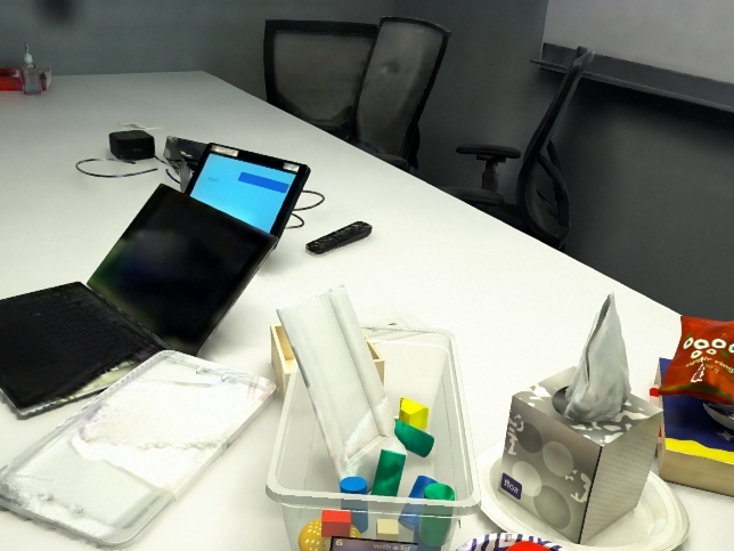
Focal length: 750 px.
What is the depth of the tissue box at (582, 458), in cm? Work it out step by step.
Physical size: about 16.6 cm
Edge pixels: (508, 423), (643, 488)
Size in pixels = sqrt((643 - 508)^2 + (488 - 423)^2) = 150 px
Depth = focal length * physical size / size in pixels = 750 * 16.6 / 150 = 83.0 cm
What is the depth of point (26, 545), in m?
0.765
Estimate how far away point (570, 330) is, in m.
1.254
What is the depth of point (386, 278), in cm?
141.7
